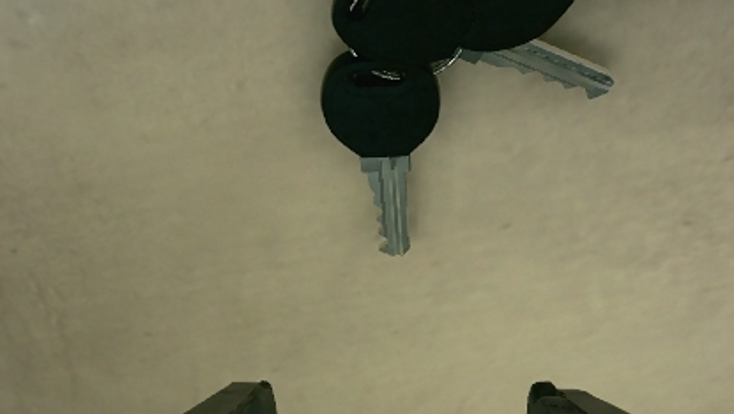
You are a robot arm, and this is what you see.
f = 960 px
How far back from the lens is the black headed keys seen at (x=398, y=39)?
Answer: 0.170 meters from the camera.
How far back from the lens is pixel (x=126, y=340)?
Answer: 0.244 meters from the camera.
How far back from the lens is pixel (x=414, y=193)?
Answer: 0.207 meters from the camera.
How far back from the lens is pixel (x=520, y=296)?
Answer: 0.231 meters from the camera.
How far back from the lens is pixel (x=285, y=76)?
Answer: 0.185 meters from the camera.
